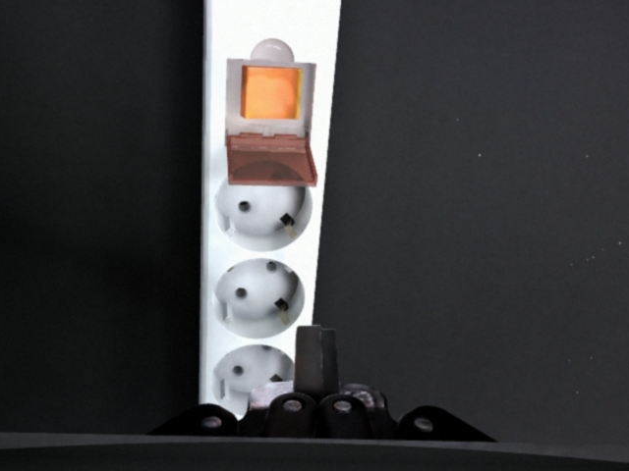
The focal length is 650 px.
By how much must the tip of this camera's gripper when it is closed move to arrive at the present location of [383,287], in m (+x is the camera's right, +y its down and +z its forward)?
(0.035, -0.010, 0.131)

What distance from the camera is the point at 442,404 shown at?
36.7 cm

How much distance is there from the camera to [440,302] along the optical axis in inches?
13.33

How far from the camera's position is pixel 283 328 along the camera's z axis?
0.285m

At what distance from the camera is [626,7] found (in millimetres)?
290

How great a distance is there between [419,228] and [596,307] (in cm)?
11.8

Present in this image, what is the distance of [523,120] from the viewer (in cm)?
30.4

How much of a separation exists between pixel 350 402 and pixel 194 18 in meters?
0.177

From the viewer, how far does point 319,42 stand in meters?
0.235

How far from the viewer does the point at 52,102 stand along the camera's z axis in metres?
0.268

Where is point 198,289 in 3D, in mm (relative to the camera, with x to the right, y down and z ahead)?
(-57, 27, 314)

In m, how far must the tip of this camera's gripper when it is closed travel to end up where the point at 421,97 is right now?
0.144

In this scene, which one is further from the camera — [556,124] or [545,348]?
[545,348]

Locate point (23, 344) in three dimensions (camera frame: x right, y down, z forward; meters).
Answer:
(-0.141, 0.053, 0.311)

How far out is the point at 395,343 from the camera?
34.5 centimetres

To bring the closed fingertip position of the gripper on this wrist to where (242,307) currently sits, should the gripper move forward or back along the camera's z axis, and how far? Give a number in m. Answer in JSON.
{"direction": "forward", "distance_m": 0.097}

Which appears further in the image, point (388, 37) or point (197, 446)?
point (388, 37)

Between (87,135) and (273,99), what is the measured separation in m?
0.088

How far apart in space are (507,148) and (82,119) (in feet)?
0.637

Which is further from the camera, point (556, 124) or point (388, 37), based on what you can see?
point (556, 124)

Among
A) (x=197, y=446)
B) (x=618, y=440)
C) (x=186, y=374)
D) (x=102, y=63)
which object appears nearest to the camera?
(x=197, y=446)

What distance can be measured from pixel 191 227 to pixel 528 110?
167mm

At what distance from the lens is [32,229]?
0.289 m

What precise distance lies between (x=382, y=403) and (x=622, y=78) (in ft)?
0.731

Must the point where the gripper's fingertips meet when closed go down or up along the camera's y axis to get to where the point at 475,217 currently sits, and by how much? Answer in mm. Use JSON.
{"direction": "up", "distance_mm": 45}

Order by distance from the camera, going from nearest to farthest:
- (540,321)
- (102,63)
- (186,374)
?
(102,63) → (186,374) → (540,321)

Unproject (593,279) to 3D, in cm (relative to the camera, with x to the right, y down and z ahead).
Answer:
(15.0, 2.4, 34.8)
